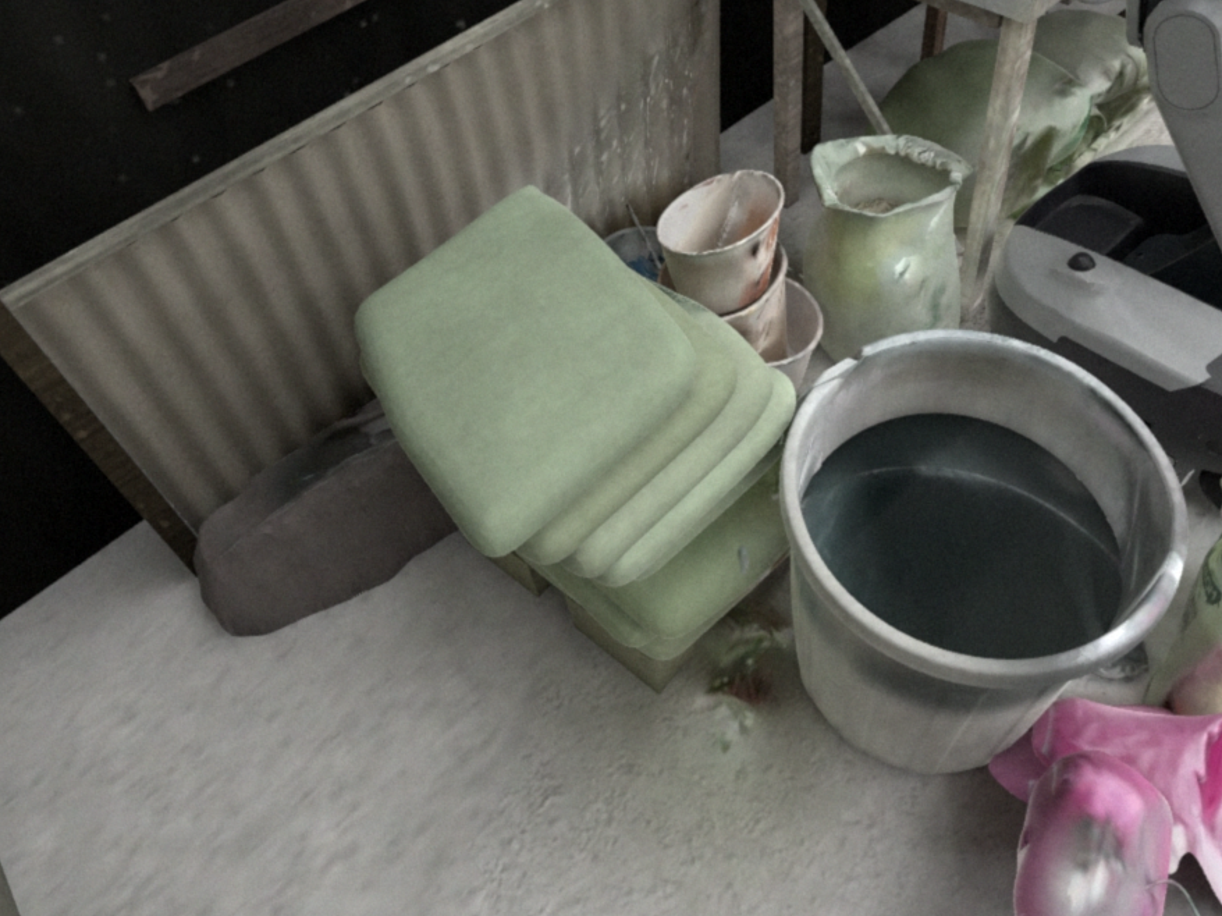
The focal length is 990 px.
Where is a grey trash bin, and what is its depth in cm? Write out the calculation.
Pixel: (935, 460)
Endpoints: (797, 654), (1118, 398)
Apparent span = √((1118 − 797)² + (654 − 398)²) = 411 px
Physical span ≈ 59.5 cm
Depth = focal length × physical span ÷ apparent span = 990 × 59.5 ÷ 411 = 143.3 cm
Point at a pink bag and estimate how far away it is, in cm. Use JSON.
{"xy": [1193, 774], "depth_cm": 135.5}
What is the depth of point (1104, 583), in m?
1.356
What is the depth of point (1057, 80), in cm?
229.0
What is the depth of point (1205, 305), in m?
1.707
